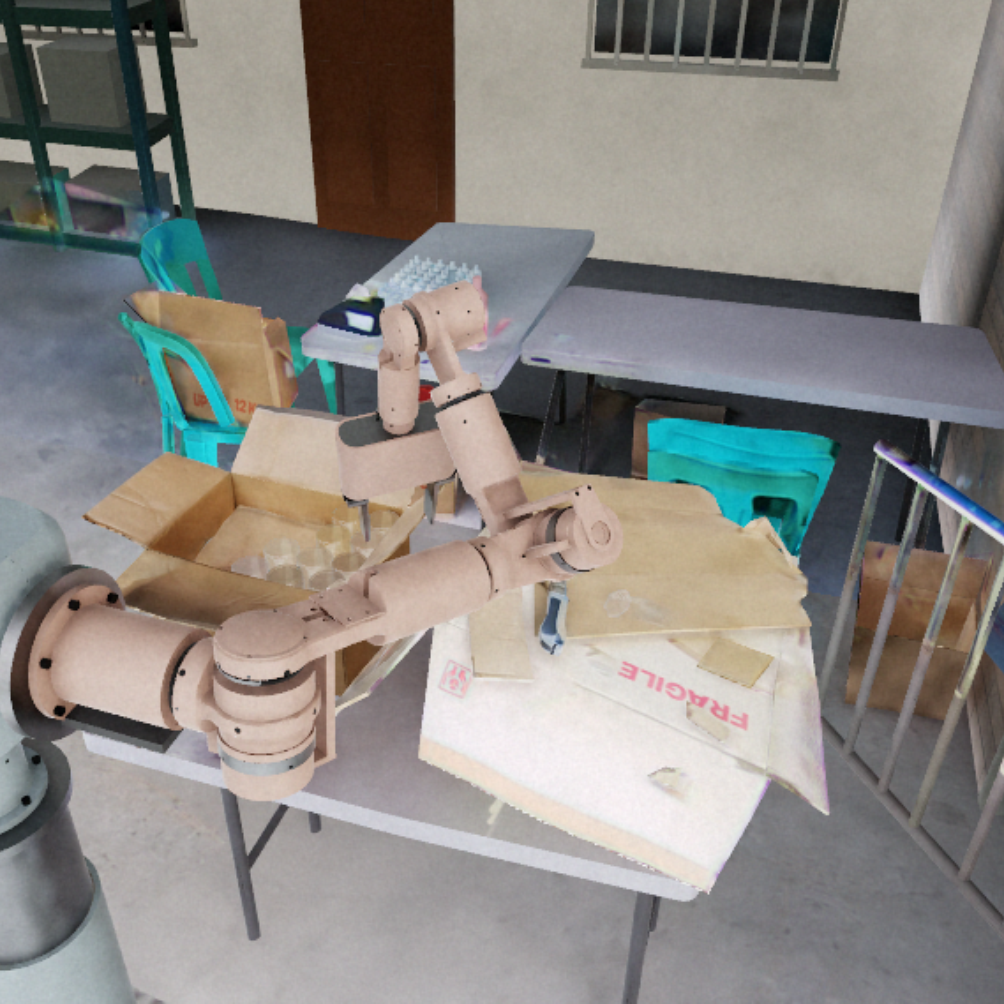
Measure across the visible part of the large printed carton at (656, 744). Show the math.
Physical span ~ 52.2 cm
Opposite edges: (423, 708), (825, 770)
Apparent span = sqrt((825 - 423)**2 + (770 - 708)**2) = 407 px
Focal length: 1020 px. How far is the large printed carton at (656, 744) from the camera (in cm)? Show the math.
Distance = focal length * physical span / apparent span = 1020 * 52.2 / 407 = 130.8 cm
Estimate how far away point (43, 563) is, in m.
0.95
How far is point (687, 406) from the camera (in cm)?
301.0
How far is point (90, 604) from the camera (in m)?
0.97
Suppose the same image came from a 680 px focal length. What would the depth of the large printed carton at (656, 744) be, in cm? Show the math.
Distance = focal length * physical span / apparent span = 680 * 52.2 / 407 = 87.2 cm
